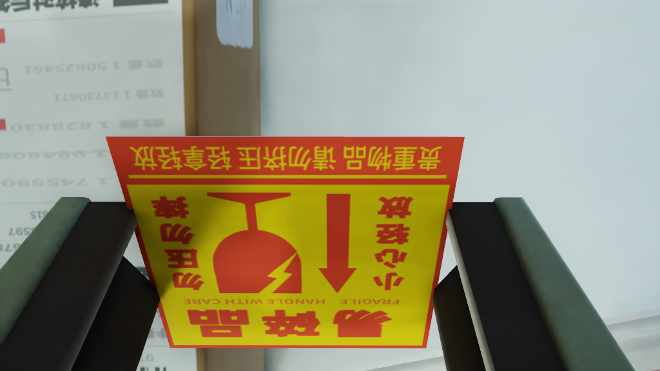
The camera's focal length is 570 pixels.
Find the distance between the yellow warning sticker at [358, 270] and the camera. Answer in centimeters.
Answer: Roughly 9.4 cm from the viewpoint.
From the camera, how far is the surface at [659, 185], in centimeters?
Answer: 17.4 cm from the camera.
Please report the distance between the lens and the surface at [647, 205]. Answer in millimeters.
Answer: The depth is 175 mm.
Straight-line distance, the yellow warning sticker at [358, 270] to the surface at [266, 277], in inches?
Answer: About 0.6 in, straight-line.
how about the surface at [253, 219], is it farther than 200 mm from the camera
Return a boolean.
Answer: false
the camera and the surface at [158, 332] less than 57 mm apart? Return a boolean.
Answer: false
